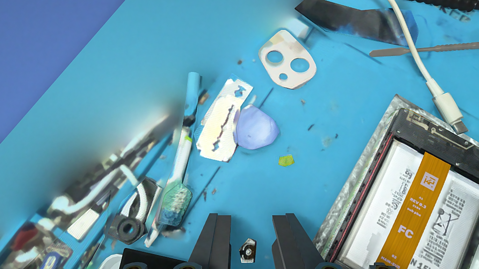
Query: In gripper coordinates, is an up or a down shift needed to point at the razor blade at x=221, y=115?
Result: The gripper should go up.
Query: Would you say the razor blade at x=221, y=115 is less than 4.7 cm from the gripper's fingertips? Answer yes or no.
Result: no
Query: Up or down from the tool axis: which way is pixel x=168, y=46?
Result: To aim directly at pixel x=168, y=46, the end effector must shift, in its own frame, up.
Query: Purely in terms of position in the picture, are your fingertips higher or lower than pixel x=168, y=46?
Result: The fingertips are lower in the picture.
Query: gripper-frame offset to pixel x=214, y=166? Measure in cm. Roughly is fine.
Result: The fingertips will meet pixel x=214, y=166 after a gripper-frame move of 2 cm left, 3 cm up and 3 cm forward.
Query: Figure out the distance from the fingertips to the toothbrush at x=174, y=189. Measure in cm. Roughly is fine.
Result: 5 cm, roughly.
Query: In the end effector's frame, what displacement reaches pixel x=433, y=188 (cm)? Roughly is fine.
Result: Move 11 cm right, 2 cm up and 1 cm forward.
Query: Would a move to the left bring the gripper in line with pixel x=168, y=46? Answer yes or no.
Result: yes
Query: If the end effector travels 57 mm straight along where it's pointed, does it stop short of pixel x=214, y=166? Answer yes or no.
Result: no
